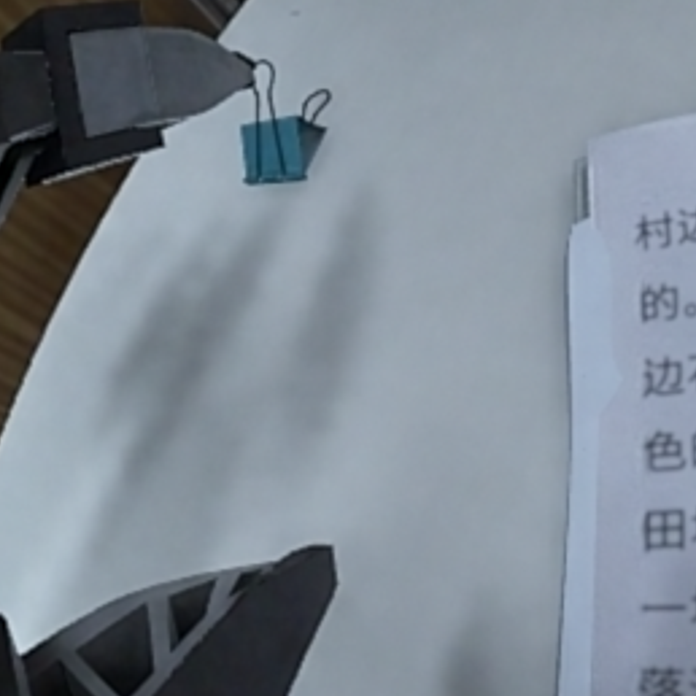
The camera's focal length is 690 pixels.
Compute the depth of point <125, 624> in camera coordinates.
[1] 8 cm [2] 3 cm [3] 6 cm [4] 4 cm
1
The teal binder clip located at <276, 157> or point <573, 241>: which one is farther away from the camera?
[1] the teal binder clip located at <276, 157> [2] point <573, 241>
1
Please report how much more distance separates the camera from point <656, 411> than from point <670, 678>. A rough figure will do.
3 cm
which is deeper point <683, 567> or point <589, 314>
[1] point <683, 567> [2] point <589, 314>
2
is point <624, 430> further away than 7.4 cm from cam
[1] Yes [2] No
1
